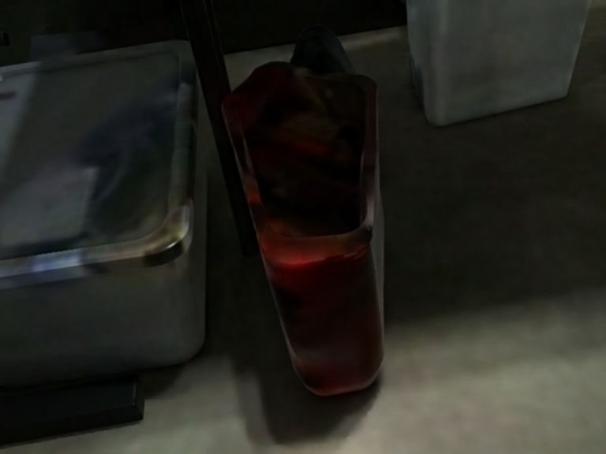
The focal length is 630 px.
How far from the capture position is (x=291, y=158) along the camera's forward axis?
869 mm

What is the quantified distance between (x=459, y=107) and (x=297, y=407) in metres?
0.73

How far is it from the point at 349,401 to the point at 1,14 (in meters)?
1.79

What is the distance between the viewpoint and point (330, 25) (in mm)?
1698

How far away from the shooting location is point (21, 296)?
804 mm

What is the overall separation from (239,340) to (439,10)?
0.68 metres

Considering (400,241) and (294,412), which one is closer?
(294,412)

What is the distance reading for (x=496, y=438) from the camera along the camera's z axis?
0.81m

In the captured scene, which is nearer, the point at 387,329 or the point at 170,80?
the point at 387,329

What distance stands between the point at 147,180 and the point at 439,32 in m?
0.63

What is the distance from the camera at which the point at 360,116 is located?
0.92m

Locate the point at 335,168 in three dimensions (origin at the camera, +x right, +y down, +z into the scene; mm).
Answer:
(44, -79, 845)

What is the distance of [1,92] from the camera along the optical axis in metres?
1.10

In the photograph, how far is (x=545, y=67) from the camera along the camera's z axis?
128.1 centimetres

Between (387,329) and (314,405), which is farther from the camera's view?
(387,329)

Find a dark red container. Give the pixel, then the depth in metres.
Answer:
(311,258), 0.659 metres

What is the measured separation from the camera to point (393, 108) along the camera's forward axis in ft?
4.57

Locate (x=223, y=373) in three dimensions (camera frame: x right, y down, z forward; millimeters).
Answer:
(-117, 217, 933)
